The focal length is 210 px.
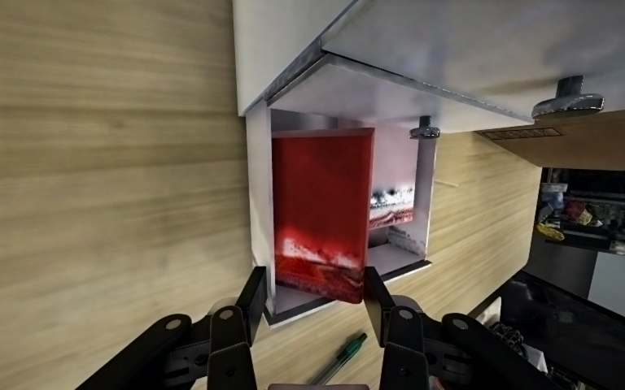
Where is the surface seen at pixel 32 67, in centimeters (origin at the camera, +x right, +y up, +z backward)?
(-13.4, 6.1, -9.8)

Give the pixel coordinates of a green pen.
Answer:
(322, 379)

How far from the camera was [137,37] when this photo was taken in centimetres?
11.4

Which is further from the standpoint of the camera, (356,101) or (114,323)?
(114,323)

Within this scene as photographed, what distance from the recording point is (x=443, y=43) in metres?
0.049

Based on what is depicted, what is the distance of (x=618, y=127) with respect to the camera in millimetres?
216

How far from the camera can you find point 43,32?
0.098 metres

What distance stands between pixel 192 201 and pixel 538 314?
1.197 meters

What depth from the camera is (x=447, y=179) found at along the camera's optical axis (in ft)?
0.959

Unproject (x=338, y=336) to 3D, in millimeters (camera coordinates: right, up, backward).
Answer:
(28, -157, -227)

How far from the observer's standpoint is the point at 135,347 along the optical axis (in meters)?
0.068

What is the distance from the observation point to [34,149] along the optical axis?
0.334ft

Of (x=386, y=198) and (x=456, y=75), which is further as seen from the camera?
(x=386, y=198)

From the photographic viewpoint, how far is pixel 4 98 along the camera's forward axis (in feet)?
0.313

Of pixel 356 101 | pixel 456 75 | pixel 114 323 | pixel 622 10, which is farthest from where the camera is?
pixel 114 323

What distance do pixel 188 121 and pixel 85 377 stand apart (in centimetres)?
16.8

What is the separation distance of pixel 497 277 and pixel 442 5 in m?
0.595

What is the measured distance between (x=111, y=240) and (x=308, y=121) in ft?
0.491
